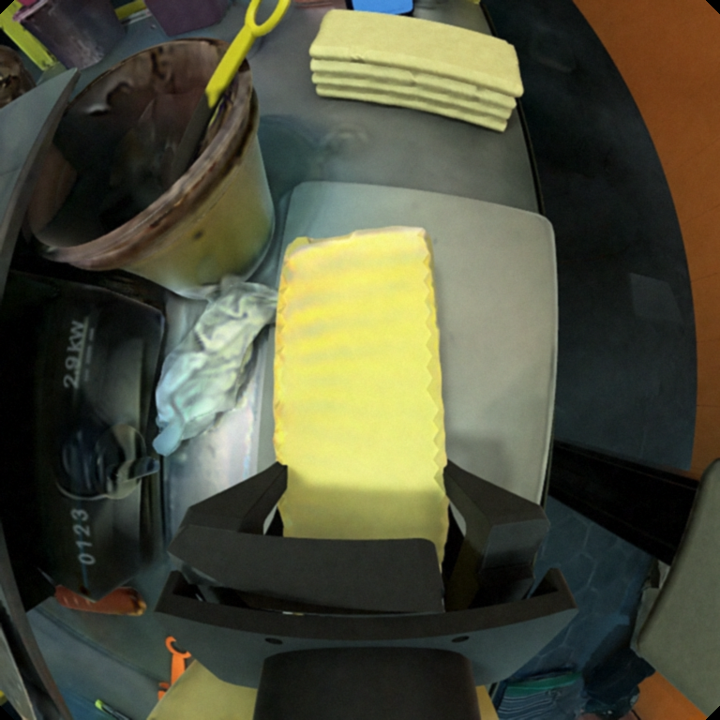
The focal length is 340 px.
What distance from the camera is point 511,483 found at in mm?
211

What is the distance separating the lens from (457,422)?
213 millimetres

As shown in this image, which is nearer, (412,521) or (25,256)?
(412,521)

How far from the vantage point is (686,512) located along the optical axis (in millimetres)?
225

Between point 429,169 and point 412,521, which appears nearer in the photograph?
point 412,521

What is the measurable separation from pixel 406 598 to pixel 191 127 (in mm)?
206

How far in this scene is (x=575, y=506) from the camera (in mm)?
419

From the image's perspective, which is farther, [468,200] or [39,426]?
[468,200]

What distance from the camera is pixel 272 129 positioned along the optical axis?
0.232 metres

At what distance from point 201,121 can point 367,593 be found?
19.4 centimetres

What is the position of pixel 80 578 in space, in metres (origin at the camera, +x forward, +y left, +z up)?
(0.133, 0.176, -0.137)

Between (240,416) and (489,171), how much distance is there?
0.861 ft

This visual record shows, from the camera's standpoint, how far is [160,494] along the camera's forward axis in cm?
21.6

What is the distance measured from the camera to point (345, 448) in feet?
0.419

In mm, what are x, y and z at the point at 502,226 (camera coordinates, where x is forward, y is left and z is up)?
(220, -103, 96)

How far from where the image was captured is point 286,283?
136mm

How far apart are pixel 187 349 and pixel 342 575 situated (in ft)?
0.578
